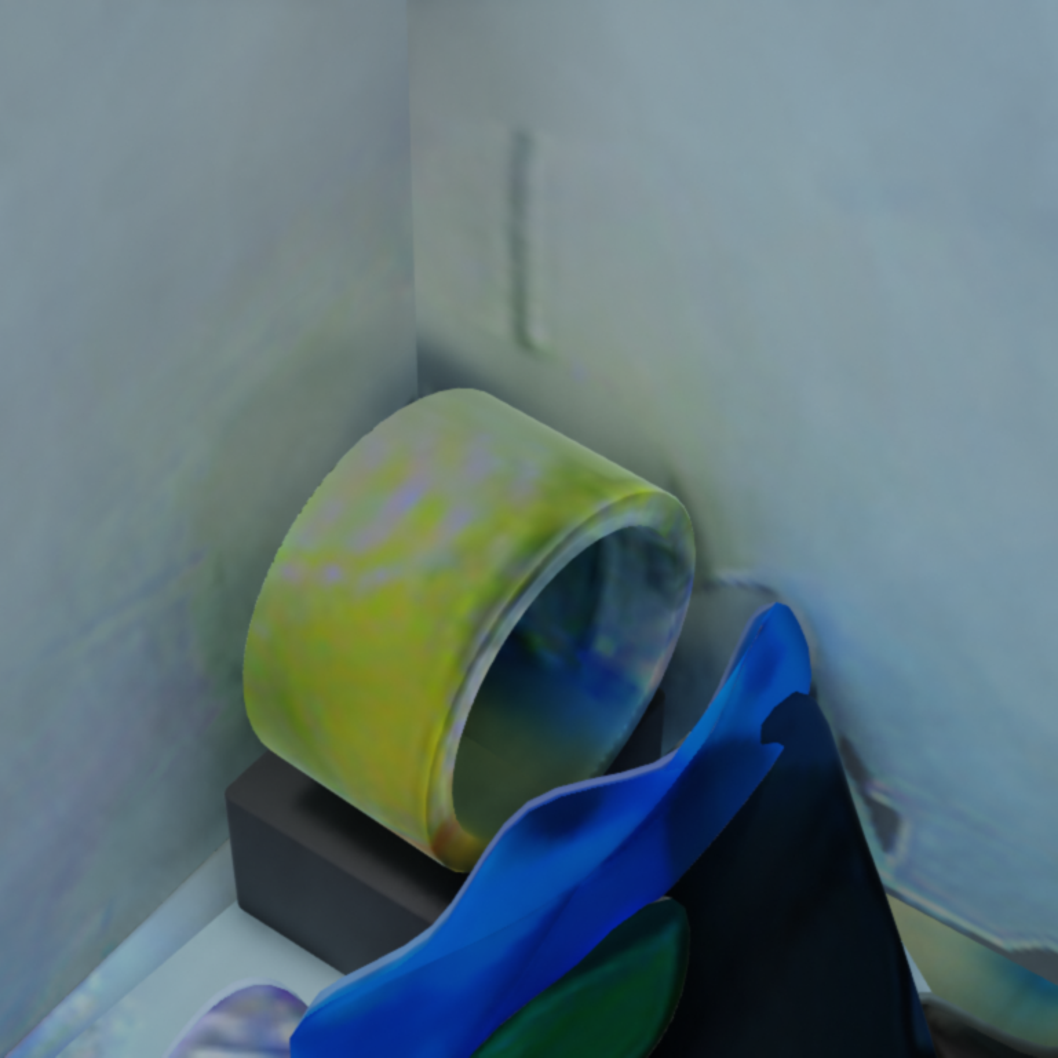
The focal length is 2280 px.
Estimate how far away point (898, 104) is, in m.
0.389
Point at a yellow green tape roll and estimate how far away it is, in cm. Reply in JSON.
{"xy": [430, 652], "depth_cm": 41.0}
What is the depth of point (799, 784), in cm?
47.2
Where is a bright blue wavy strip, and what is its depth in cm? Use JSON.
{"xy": [595, 858], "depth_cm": 42.6}
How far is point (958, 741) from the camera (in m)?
0.475
